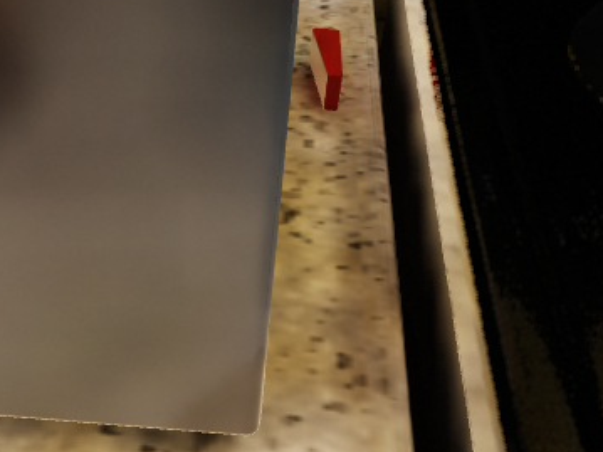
Input: What distance separates the red block seen at column 328, row 66 from the camera?
1) 32 inches
2) 17 inches
3) 61 inches
4) 9 inches
Output: 2) 17 inches
Input: Give the 3D distance separating the spot at column 377, row 167 and the spot at column 54, row 130.
1) 9 inches
2) 5 inches
Output: 1) 9 inches
Input: depth of the spot at column 113, row 286
1) 15 inches
2) 9 inches
Output: 2) 9 inches
Input: The spot at column 54, row 130 or the spot at column 377, row 167, farther from camera?
1) the spot at column 377, row 167
2) the spot at column 54, row 130
Output: 1) the spot at column 377, row 167
Input: How far away from the viewer does the spot at column 210, row 298 sit?
1) 28 inches
2) 15 inches
3) 9 inches
Output: 3) 9 inches
